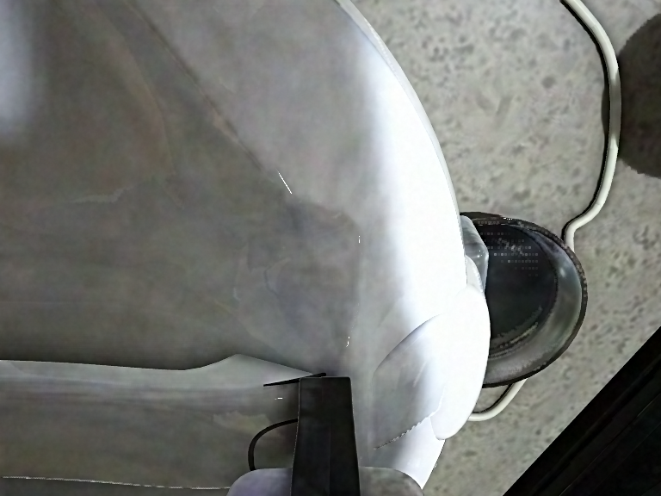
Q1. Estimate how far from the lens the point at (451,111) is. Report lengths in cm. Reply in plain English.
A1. The camera is 38.4 centimeters from the point at (451,111).

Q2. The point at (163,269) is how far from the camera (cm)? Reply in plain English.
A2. Its depth is about 14.7 centimeters.

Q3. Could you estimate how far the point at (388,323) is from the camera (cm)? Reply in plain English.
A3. I'd estimate 14.9 centimeters.

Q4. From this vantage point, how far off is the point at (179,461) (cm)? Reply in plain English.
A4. Looks like 14.0 centimeters.

